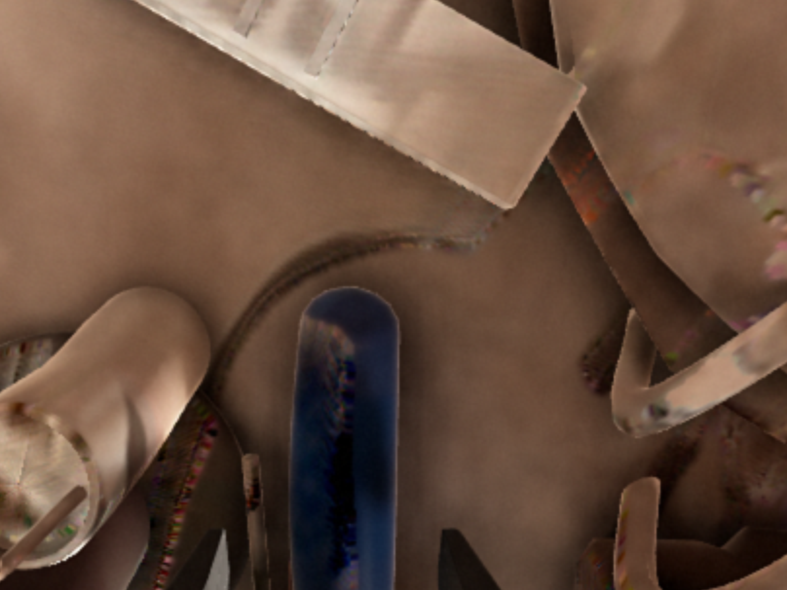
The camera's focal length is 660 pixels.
Q1. Would a 3 cm advance of the TCP along its approach vector fall short of the blue handled screwdriver near [361, 361]? Yes or no?
A1. no

Q2. Check the wrist cam and decide if the hand goes up or down to aim at the blue handled screwdriver near [361, 361]. Answer in a sentence.
A2. Pointing the TCP at the blue handled screwdriver near [361, 361] means moving it in the image up.

Q3. Along the approach direction, how far must the gripper still advance to reach the white plastic strip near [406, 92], in centimetres? Answer in a sentence.
A3. The forward distance from the fingertips along the tool axis to the white plastic strip is 1.0 cm.

